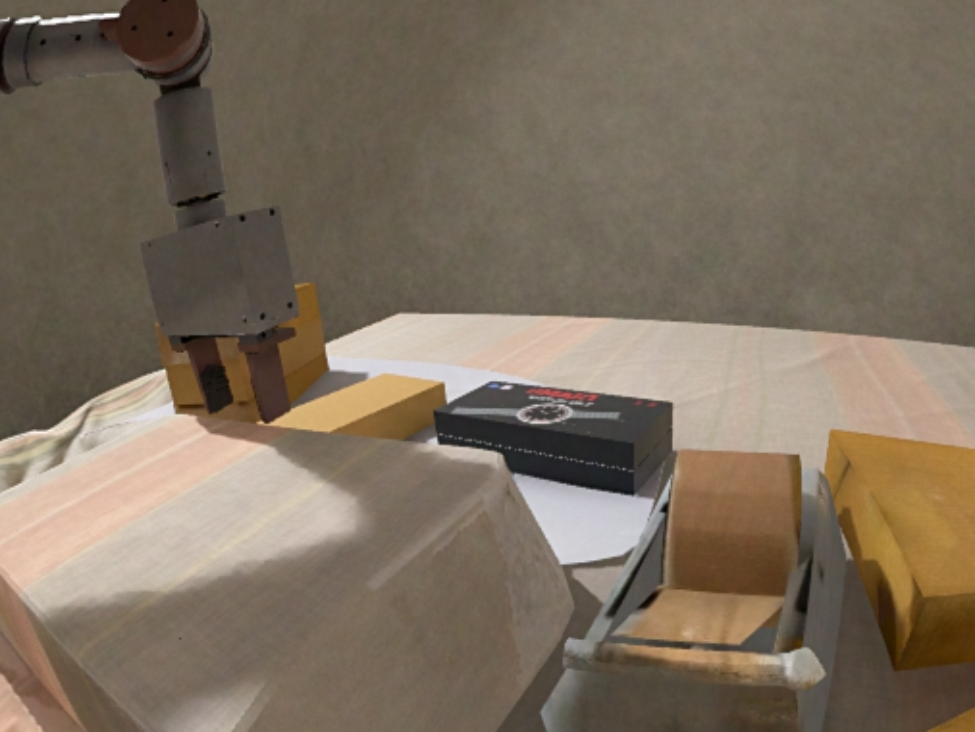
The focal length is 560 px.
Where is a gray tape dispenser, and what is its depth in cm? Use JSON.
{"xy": [636, 711], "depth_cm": 15.3}
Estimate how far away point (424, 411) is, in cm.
58.3
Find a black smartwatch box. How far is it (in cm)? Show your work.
Pixel: (523, 409)
Endpoints: (435, 409), (662, 437)
Size in pixels = sqrt((662 - 435)**2 + (437 - 409)**2) = 229 px
Physical size ~ 20.0 cm
Depth = focal length * physical size / size in pixels = 560 * 20.0 / 229 = 48.9 cm
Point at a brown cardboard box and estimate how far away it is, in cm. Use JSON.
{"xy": [941, 576], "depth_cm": 17.0}
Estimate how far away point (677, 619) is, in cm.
17.0
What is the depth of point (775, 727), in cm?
13.6
